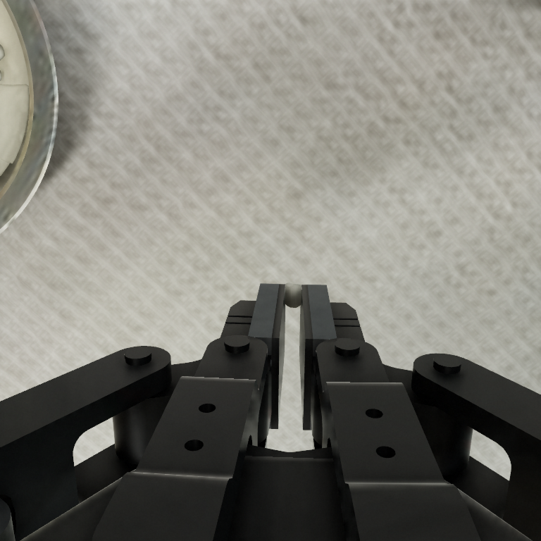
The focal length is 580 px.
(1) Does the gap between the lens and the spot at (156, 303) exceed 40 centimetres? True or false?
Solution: False
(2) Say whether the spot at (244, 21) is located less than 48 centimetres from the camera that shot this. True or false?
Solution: True
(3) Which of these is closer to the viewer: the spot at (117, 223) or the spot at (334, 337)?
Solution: spot at (334, 337)
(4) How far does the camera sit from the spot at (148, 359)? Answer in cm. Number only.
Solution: 10.8
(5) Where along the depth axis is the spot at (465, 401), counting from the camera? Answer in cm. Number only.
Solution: 9.7
